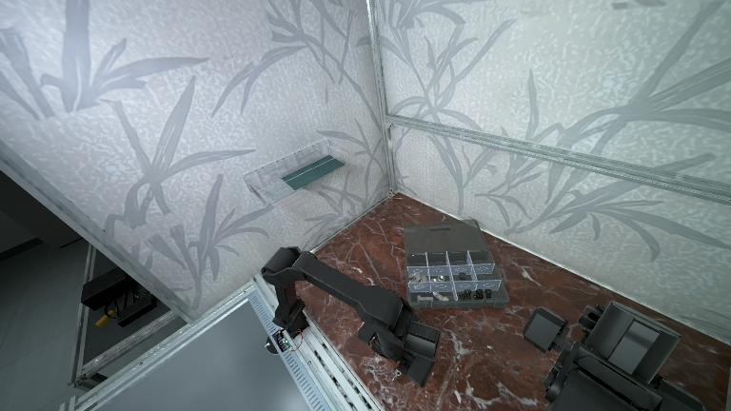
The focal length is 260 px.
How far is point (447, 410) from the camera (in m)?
0.614
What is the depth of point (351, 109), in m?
1.043
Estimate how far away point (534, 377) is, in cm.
63.5
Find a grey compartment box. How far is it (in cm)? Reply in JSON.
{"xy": [436, 254], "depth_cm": 92.2}
